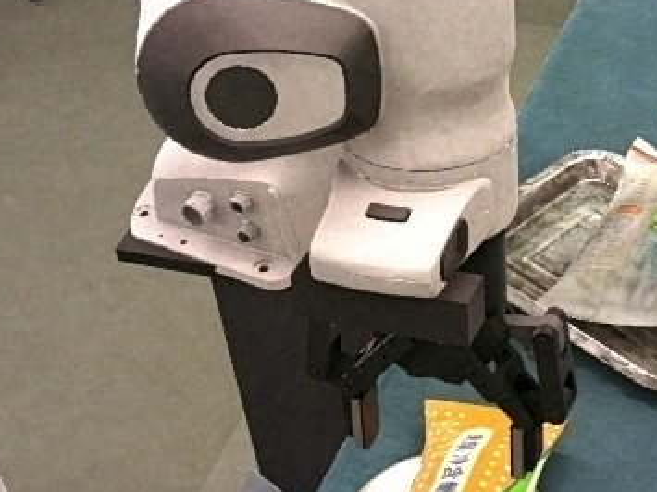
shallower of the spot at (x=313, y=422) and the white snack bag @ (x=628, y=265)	white snack bag @ (x=628, y=265)
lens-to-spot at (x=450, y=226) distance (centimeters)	78.4
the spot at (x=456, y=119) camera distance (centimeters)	78.6
